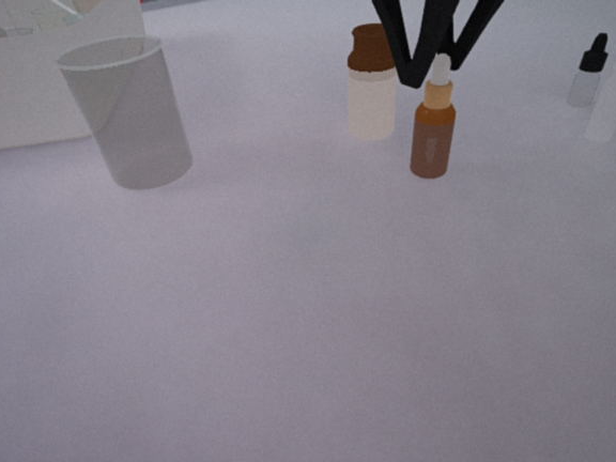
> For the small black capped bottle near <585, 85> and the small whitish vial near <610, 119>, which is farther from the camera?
the small black capped bottle
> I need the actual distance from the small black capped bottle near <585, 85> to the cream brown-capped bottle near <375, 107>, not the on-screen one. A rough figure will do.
19 cm
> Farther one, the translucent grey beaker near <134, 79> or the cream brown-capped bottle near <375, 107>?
the cream brown-capped bottle
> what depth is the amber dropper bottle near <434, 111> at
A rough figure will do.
27 cm
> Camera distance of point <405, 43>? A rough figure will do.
24 cm
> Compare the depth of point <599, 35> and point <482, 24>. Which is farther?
point <599, 35>
